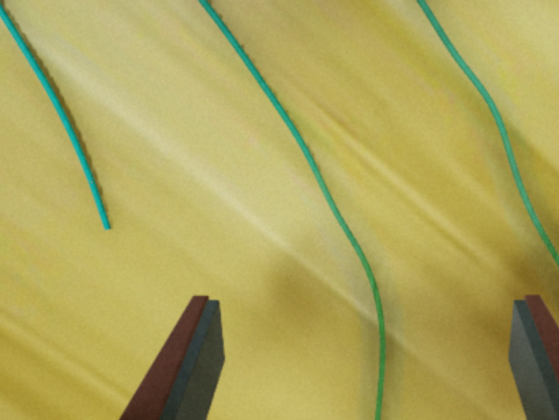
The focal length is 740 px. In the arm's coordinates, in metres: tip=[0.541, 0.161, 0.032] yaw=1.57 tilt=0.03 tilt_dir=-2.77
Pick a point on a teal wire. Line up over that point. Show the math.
Teal wire: at (37, 72)
Where the gripper would land: (368, 220)
Error right in the picture ≈ -0.112 m
Error up in the picture ≈ 0.056 m
Picture right, in the arm's axes = (cos(yaw), sin(yaw)) = (cos(1.57), sin(1.57)) = (0.001, 1.000)
Picture up, in the arm's axes = (-sin(yaw), cos(yaw)) = (-1.000, 0.001)
Move = error right × picture right + error up × picture up = -0.112 × (0.001, 1.000) + 0.056 × (-1.000, 0.001) = (-0.056, -0.112) m
New position = tip + move = (0.541, 0.161) + (-0.056, -0.112) = (0.485, 0.049) m
Distance to move = √((-0.056)² + (-0.112)²) = 0.125 m
Lined up before moving (within 0.02 m)? 0.125 ≥ 0.02, so no
